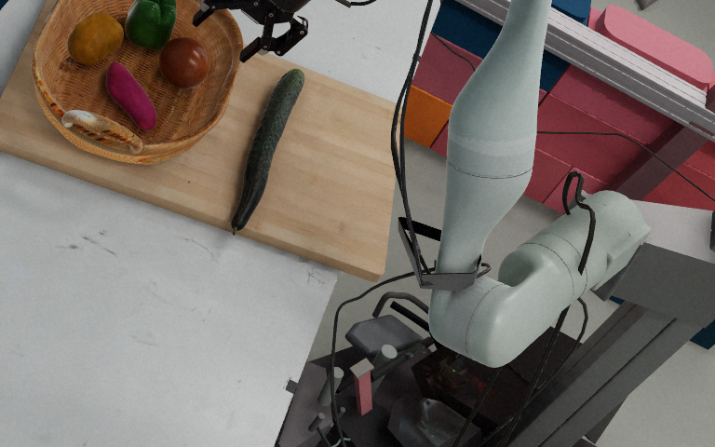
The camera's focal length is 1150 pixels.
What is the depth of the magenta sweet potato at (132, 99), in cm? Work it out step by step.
Real size ≈ 10.7 cm
Edges: (108, 69), (154, 127)
Size in pixels = √((154 − 108)² + (127 − 69)²) = 74 px
Distance = focal length × real size / size in pixels = 1150 × 10.7 / 74 = 166.3 cm
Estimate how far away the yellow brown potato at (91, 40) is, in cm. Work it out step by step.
Real size ≈ 8.4 cm
Edges: (73, 59), (114, 18)
Size in pixels = √((114 − 73)² + (59 − 18)²) = 58 px
Distance = focal length × real size / size in pixels = 1150 × 8.4 / 58 = 166.6 cm
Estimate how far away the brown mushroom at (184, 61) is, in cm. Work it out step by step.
Real size ≈ 7.2 cm
Edges: (184, 37), (184, 88)
Size in pixels = 88 − 37 = 51 px
Distance = focal length × real size / size in pixels = 1150 × 7.2 / 51 = 162.4 cm
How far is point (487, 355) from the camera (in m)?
1.252
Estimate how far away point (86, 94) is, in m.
1.579
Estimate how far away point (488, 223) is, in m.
1.225
